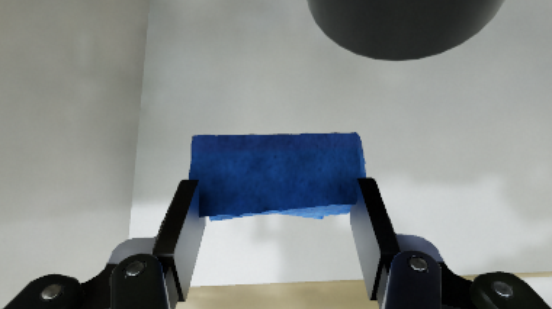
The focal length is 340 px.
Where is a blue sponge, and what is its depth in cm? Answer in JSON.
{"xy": [283, 164], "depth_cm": 12.2}
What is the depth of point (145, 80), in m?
0.591
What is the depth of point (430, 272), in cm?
8.3
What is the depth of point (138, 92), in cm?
57.7
